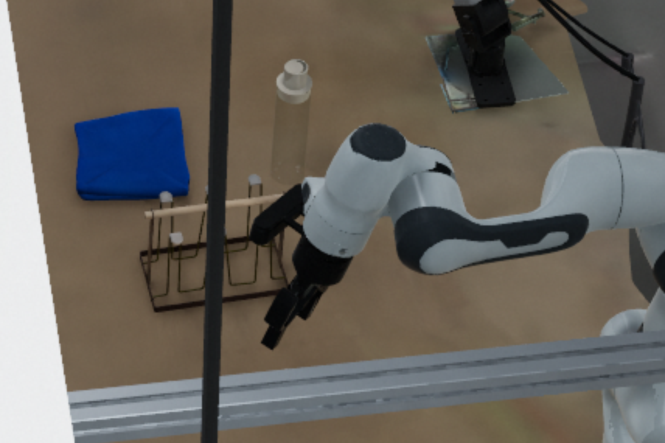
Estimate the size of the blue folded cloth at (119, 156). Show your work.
Physical span ≈ 18.4 cm
Endpoints: (78, 161), (184, 150)
Span in pixels = √((184 − 78)² + (161 − 150)²) = 107 px
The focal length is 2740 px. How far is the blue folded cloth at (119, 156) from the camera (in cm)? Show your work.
Depth = focal length × physical span / span in pixels = 2740 × 18.4 / 107 = 471.2 cm
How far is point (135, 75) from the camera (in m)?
4.85
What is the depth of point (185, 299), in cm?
449.7
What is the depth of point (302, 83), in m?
4.52
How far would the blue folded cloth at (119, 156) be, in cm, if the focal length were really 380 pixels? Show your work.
Depth = focal length × physical span / span in pixels = 380 × 18.4 / 107 = 65.3 cm
